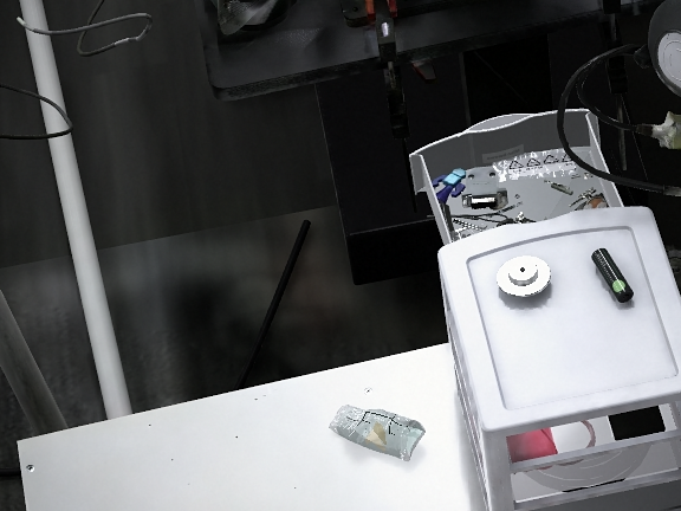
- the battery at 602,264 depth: 6 feet
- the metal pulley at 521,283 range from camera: 6 feet
